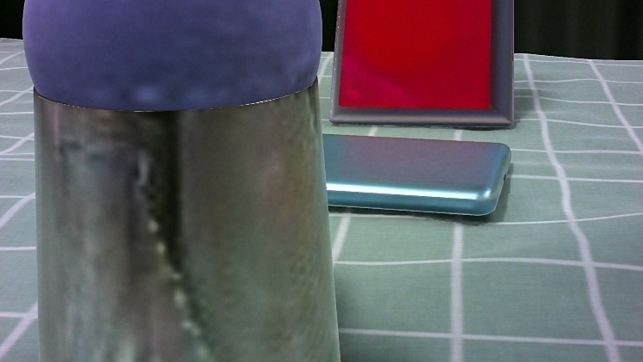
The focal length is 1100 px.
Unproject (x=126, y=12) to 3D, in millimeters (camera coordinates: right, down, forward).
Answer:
(-37, -32, 210)

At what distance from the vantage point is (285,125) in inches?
8.96

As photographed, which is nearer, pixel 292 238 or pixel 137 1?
pixel 137 1

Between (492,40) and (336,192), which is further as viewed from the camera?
(492,40)

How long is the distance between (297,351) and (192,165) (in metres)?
0.050

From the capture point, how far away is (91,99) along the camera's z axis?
21.7 cm

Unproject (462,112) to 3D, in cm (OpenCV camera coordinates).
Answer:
(6.5, -3.2, 50.6)

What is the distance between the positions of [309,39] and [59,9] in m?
0.051

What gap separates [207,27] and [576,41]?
731 mm

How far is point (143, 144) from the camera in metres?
0.217

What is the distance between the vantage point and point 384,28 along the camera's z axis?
53.0 centimetres

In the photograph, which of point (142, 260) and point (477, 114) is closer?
point (142, 260)

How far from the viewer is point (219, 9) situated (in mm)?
212

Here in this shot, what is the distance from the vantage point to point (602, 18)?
35.61 inches

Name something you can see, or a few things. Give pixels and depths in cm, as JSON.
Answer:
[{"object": "smartphone", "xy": [347, 168], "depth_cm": 40.6}]

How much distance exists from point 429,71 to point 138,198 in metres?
0.315

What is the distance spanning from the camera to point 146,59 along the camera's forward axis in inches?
8.30

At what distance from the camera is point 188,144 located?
0.712 feet
